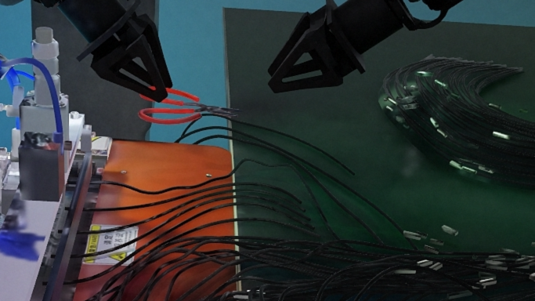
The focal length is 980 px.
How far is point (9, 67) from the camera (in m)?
0.918
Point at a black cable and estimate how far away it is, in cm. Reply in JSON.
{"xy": [332, 197], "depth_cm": 111.5}
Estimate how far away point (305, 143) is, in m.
1.247
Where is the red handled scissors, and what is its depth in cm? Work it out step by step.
Pixel: (207, 109)
Edges: (138, 111), (242, 111)
Size in the image = 242 - 138 = 104 px
Physical size ≈ 12.2 cm
Depth = focal length * physical size / size in the image = 980 * 12.2 / 104 = 115.0 cm
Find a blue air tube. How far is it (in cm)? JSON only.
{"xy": [56, 104], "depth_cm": 87.0}
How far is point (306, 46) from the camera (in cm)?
104.3
